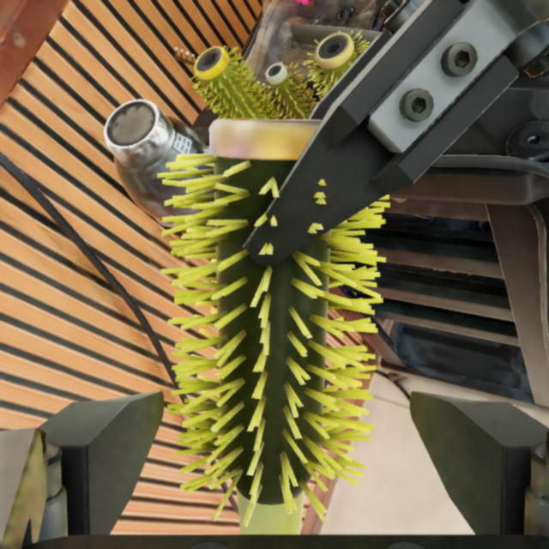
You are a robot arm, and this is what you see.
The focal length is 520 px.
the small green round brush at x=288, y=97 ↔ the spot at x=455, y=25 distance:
385 mm
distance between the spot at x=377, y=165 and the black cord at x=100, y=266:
489 mm
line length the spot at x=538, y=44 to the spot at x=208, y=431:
112 mm
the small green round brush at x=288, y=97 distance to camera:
458 mm
